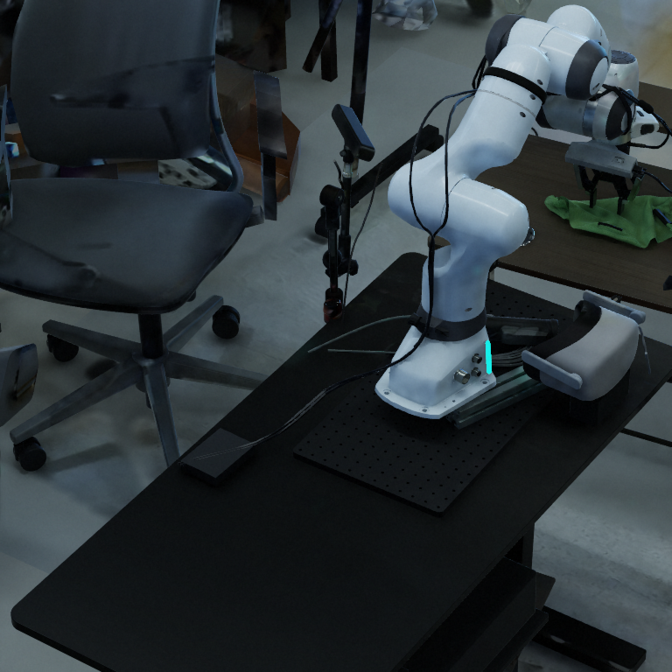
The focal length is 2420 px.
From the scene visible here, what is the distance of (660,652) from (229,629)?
50.94 inches

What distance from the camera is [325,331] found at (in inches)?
175.12

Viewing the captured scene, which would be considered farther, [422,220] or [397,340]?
[397,340]

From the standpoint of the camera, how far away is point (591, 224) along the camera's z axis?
15.506ft

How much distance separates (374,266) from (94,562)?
2054 millimetres

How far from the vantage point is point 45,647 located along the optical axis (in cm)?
484.7

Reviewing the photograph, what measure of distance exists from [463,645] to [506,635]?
0.477ft

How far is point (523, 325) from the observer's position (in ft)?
14.281

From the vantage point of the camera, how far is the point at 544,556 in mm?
5037

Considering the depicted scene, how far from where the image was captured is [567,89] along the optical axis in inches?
162.01

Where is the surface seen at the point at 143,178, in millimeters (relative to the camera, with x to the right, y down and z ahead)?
(-423, -348, 5323)

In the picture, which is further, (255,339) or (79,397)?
(255,339)

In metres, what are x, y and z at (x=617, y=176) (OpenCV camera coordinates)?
(0.546, -0.310, 4.693)

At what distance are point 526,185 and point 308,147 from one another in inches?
59.12

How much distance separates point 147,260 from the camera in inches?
197.03

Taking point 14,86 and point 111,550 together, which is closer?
point 111,550

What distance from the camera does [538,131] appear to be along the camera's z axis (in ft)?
20.784
